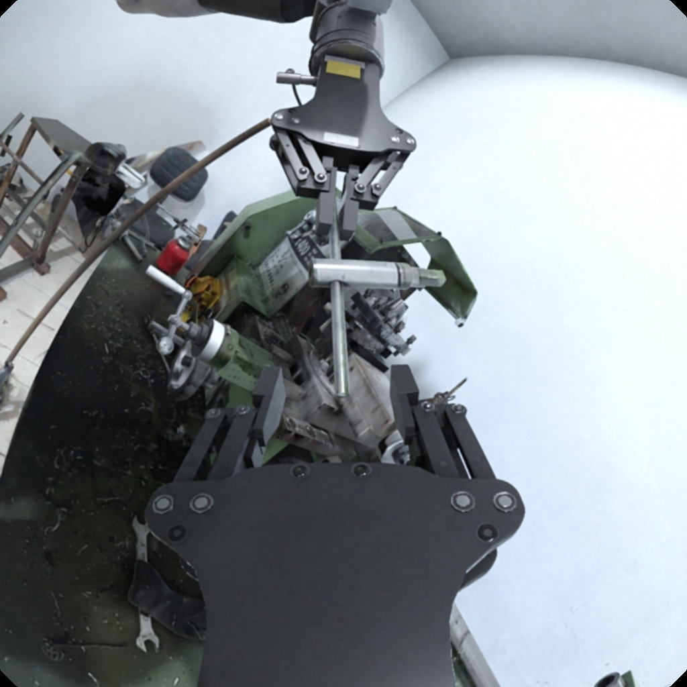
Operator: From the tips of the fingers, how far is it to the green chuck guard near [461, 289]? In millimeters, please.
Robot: approx 405 mm
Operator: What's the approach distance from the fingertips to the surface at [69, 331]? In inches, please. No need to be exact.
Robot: 8 in forward.
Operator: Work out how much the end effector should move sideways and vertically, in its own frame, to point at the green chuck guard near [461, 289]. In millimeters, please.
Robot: Move the gripper 184 mm to the right and 68 mm down.
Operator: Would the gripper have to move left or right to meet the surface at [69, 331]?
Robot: Hmm, left.
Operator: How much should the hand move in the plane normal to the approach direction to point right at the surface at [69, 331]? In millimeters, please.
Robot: To line the gripper up with the surface at [69, 331] in its own frame, it should move 371 mm to the left and 63 mm down.
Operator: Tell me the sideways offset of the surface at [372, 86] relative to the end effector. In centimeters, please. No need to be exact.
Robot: Probably 2 cm to the right.
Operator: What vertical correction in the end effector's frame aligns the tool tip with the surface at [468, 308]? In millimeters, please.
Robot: For the arm to point straight at the surface at [468, 308], its up/down shift in the gripper frame is 90 mm down.
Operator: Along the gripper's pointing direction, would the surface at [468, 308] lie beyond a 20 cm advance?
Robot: yes
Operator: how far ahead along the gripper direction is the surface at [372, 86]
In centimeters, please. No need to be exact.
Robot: Approx. 12 cm.
